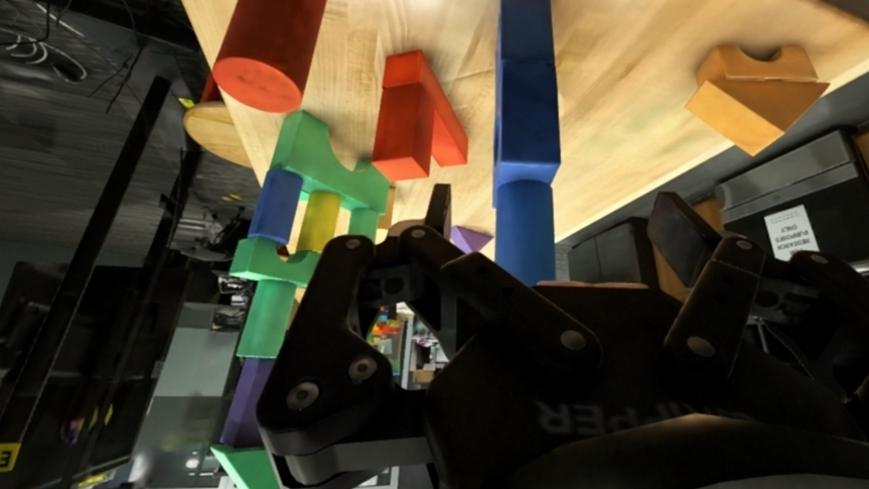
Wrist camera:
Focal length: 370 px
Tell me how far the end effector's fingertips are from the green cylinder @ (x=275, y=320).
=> About 335 mm from the green cylinder @ (x=275, y=320).
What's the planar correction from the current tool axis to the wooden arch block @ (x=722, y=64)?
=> Aligning the claw with the wooden arch block @ (x=722, y=64) in gripper coordinates takes 176 mm to the right and 30 mm up.
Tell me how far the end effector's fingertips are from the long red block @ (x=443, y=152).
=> About 277 mm from the long red block @ (x=443, y=152).
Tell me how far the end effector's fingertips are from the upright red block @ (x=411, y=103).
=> About 191 mm from the upright red block @ (x=411, y=103).
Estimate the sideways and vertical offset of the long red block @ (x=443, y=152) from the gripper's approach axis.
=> The sideways and vertical offset from the gripper's axis to the long red block @ (x=443, y=152) is 72 mm to the left and 78 mm down.
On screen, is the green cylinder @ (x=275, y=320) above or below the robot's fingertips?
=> In the shot, the green cylinder @ (x=275, y=320) is below the robot's fingertips.
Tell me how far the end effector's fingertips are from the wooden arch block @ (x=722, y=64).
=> About 256 mm from the wooden arch block @ (x=722, y=64).
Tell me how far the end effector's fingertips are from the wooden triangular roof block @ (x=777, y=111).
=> About 256 mm from the wooden triangular roof block @ (x=777, y=111).
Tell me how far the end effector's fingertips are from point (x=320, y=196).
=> About 350 mm from point (x=320, y=196).
